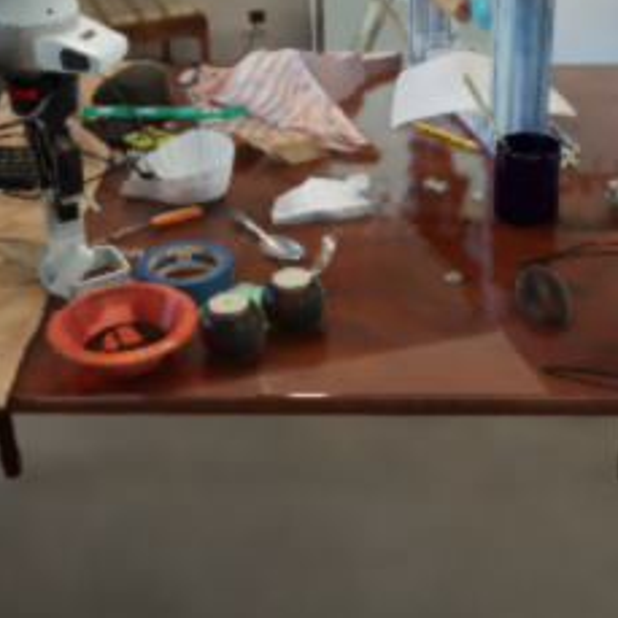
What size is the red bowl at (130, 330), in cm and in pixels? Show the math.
Physical size: about 14.9 cm
Edge pixels: (45, 330), (194, 330)
Size in the image = 194 - 45 = 149 px
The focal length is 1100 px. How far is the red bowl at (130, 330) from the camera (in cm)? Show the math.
Distance = focal length * physical size / size in the image = 1100 * 14.9 / 149 = 110.0 cm
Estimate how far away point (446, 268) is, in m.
1.29
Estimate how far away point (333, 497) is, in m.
2.11
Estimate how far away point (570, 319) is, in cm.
118.8
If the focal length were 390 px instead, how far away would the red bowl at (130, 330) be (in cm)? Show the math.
Distance = focal length * physical size / size in the image = 390 * 14.9 / 149 = 39.0 cm
